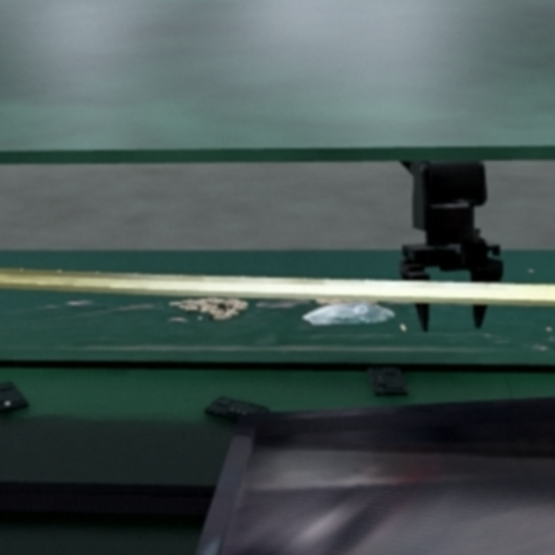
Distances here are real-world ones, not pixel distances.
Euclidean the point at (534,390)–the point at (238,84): 740 mm
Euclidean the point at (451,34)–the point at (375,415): 335 mm
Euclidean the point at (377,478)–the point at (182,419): 608 mm
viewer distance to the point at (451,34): 948 mm
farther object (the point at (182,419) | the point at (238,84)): the point at (182,419)
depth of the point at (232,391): 1384 mm
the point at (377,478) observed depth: 737 mm
